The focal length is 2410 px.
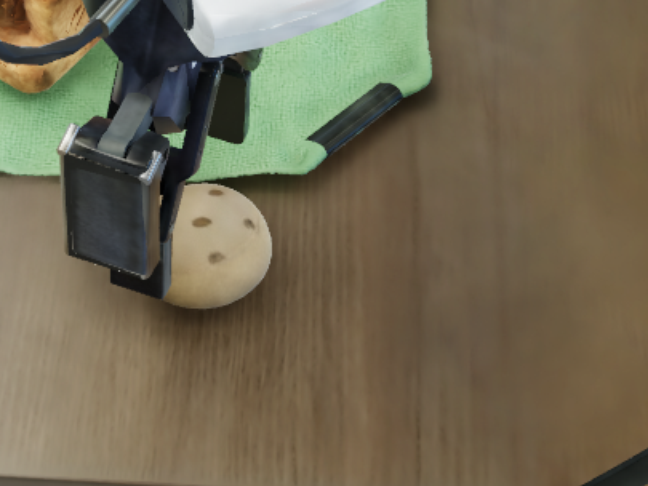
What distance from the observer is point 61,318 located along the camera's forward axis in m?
0.919

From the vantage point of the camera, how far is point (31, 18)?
3.156 ft

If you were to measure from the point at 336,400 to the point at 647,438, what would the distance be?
0.116m

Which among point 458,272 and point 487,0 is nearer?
point 458,272

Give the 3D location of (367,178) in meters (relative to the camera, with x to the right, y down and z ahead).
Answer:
(0.017, -0.026, 0.971)

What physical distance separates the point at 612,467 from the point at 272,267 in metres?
0.154

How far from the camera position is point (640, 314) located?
0.935 meters

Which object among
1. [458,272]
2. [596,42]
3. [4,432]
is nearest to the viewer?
[4,432]

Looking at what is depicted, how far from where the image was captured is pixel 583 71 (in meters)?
1.015

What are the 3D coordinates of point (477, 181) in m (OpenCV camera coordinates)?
(0.062, -0.025, 0.973)

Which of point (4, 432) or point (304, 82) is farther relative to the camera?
point (304, 82)

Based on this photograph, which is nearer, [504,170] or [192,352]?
[192,352]

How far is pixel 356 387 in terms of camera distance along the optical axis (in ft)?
2.973

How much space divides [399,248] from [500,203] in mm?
48

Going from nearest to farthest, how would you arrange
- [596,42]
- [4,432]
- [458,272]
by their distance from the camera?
[4,432]
[458,272]
[596,42]

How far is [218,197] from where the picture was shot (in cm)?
92.3

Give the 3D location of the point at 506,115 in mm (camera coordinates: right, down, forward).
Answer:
(75, -52, 996)

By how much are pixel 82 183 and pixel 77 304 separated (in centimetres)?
13.4

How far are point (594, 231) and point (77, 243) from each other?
0.235m

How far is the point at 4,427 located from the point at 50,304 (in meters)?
0.059

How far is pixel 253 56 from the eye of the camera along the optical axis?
0.870 meters

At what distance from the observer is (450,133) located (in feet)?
3.244

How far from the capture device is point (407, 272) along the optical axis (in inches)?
37.09
